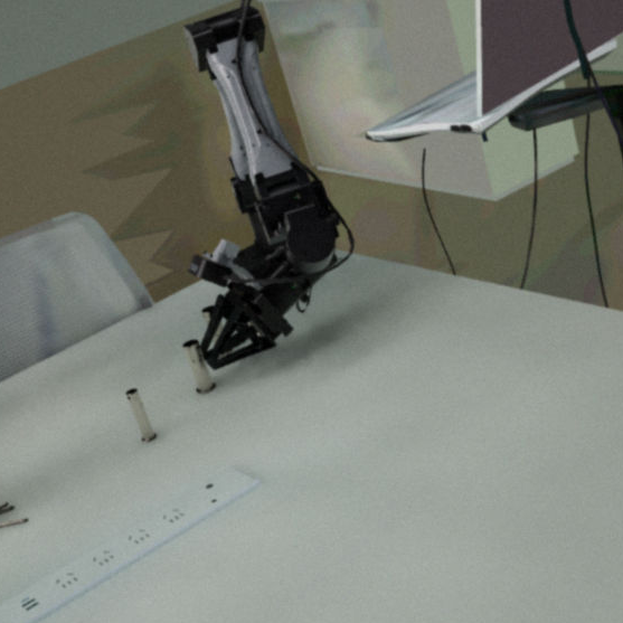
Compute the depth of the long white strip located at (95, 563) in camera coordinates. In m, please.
1.2 metres.

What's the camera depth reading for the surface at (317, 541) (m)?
1.1 metres.

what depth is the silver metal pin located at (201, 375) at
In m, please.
1.5 metres.

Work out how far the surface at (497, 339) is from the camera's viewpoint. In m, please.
1.4 metres.

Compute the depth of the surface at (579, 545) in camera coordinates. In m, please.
1.0 metres.

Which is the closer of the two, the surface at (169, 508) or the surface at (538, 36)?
The surface at (169, 508).

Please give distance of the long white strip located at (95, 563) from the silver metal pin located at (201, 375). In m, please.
0.3 metres.

